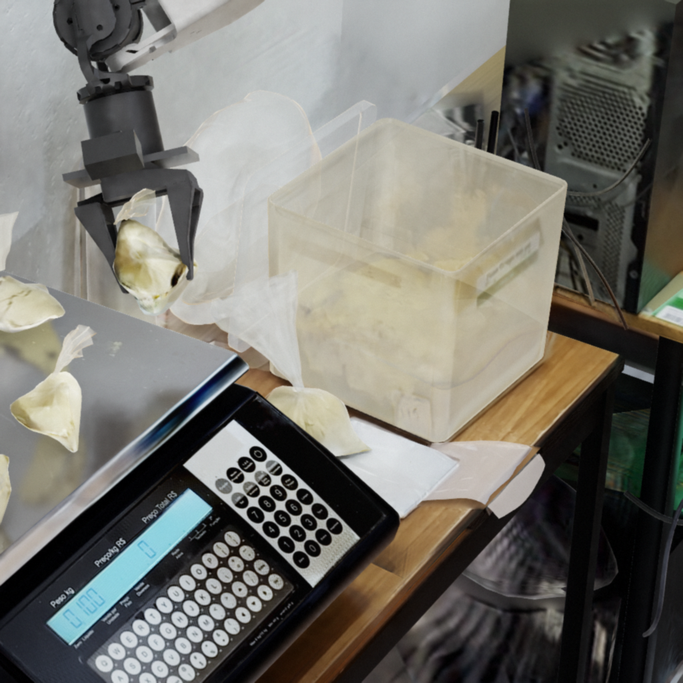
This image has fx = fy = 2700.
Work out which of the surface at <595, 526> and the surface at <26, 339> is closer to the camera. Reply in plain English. the surface at <26, 339>
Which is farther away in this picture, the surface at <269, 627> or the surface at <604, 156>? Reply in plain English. Probably the surface at <604, 156>.
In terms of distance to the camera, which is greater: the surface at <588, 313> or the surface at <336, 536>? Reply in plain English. The surface at <588, 313>, by depth.
